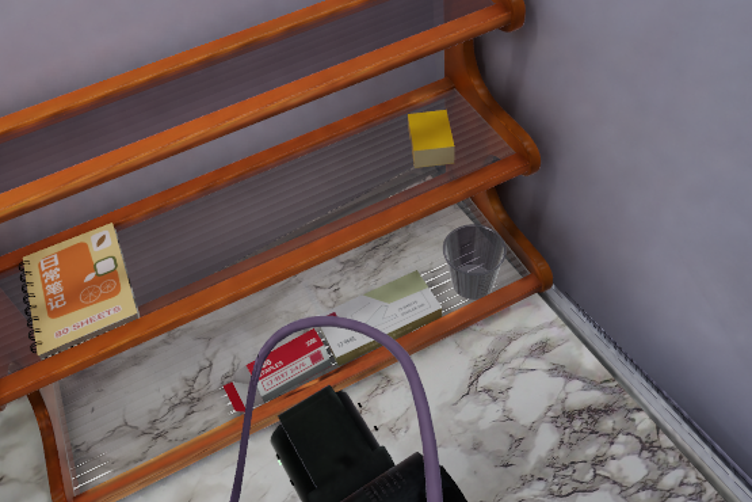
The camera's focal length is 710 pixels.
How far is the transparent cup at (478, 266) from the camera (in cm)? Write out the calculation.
Real size ≈ 7.2 cm
Opposite edges: (467, 225), (487, 295)
Size in the image = sqrt((487 - 467)^2 + (295 - 225)^2) = 73 px
Distance = focal length * real size / size in the image = 710 * 7.2 / 73 = 70.0 cm
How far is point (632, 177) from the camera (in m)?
0.565
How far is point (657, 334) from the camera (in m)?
0.641
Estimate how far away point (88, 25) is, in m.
0.548
